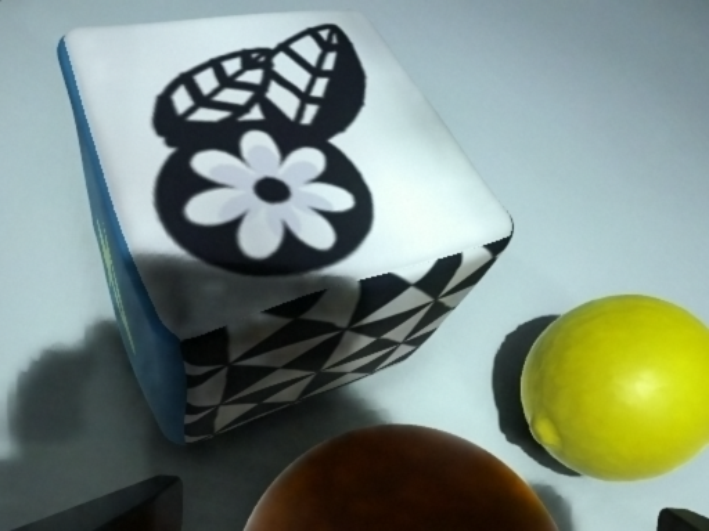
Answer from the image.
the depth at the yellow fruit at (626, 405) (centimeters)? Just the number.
15.7
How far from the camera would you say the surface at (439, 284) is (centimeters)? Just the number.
13.3
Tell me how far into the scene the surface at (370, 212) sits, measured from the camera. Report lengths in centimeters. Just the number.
12.2
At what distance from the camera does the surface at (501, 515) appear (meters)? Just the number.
0.109
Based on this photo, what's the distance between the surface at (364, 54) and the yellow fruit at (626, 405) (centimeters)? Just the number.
11.3
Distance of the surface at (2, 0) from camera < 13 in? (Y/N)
Y
